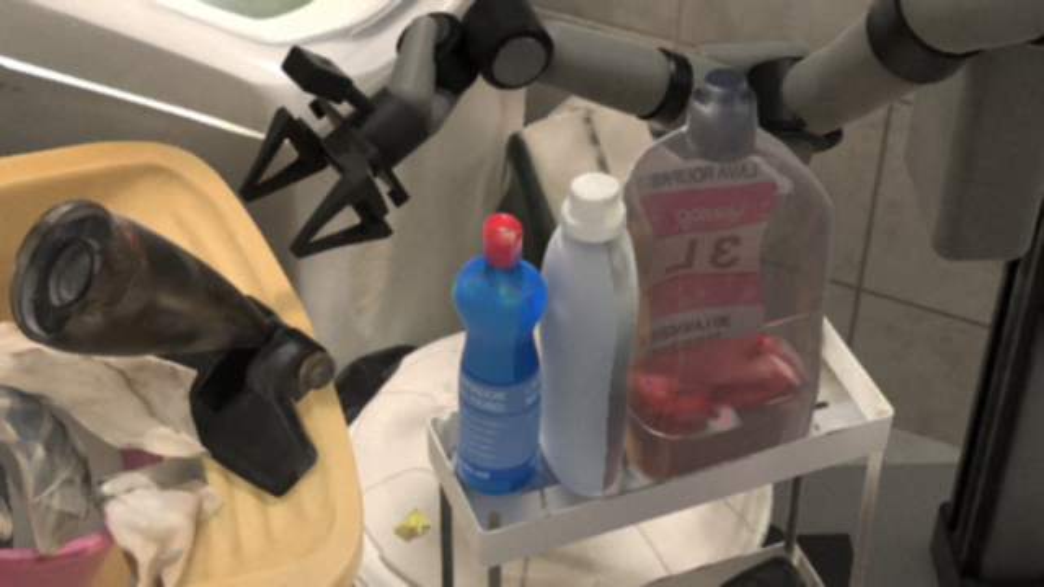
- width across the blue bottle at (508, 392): 0.06 metres.
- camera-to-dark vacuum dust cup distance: 1.59 metres.
